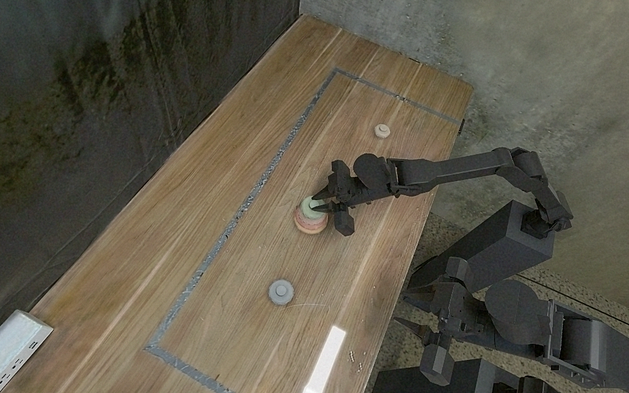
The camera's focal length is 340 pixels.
<question>In this image, is point (576, 224) over 0.87m away from the camera?</question>
<answer>yes</answer>
<question>Can you estimate how far point (419, 6) is from point (126, 26) (metres)?</question>
<answer>0.967m</answer>
<question>What's the depth of point (296, 91) in this frame (metres)?</question>
<answer>1.178m</answer>
